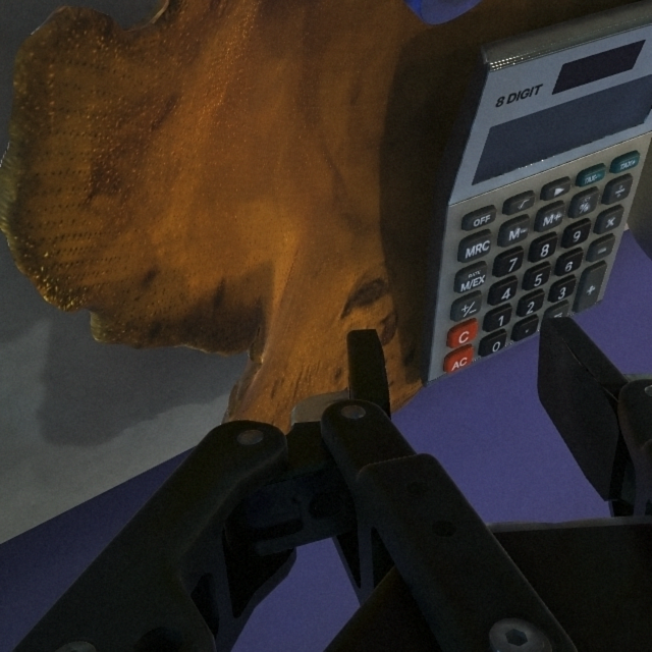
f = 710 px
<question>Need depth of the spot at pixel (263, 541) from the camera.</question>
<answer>0.120 metres or so.</answer>
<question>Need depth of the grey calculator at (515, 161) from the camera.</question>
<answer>0.234 metres or so.</answer>
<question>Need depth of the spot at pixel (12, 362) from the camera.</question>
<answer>0.191 metres or so.</answer>
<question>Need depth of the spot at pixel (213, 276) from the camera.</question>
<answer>0.147 metres or so.</answer>
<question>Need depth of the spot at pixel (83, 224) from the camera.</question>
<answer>0.102 metres or so.</answer>
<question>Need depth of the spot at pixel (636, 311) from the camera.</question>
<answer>0.563 metres or so.</answer>
